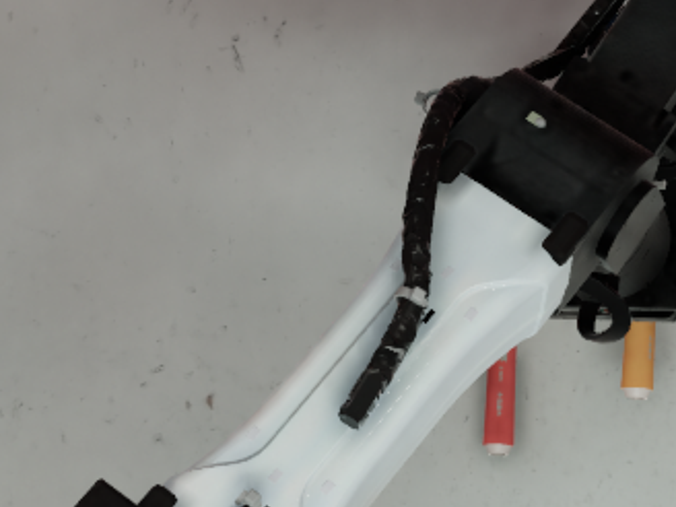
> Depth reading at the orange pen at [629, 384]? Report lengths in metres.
0.988 metres
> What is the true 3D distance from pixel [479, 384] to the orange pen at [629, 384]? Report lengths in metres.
0.093 metres
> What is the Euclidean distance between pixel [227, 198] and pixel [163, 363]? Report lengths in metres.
0.099 metres
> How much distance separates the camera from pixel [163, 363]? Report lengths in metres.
1.079 metres
